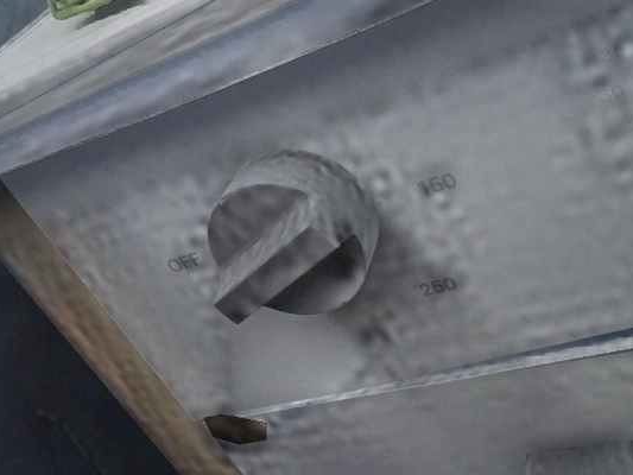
please estimate depth for the oven knob at pixel (x=270, y=249)
Use cm. Digits only. Answer: 20.1
Which is further off, point (x=406, y=439) or point (x=361, y=215)? Answer: point (x=406, y=439)
Is point (x=590, y=445) set back farther from the camera than point (x=321, y=163)? (Y/N) Answer: Y.
Where along the depth axis is point (x=108, y=276), counting from the camera, in cm? Digits only. Answer: 25.4
What's the camera depth reading for point (x=51, y=242), in cm? Digits only. Answer: 25.3
